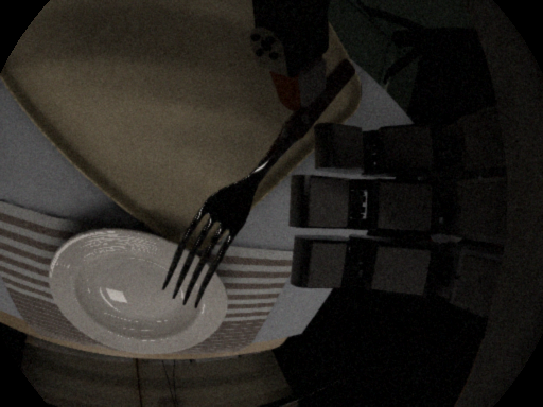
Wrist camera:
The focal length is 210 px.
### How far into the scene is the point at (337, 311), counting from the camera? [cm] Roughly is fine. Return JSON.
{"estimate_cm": 153}

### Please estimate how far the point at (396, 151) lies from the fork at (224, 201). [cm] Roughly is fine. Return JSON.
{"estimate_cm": 11}

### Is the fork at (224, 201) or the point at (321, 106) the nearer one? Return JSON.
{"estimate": "fork at (224, 201)"}

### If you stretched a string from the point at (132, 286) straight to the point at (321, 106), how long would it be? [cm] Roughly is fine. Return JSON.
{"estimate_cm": 25}

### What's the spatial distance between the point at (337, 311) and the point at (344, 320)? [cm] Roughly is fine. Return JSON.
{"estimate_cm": 11}

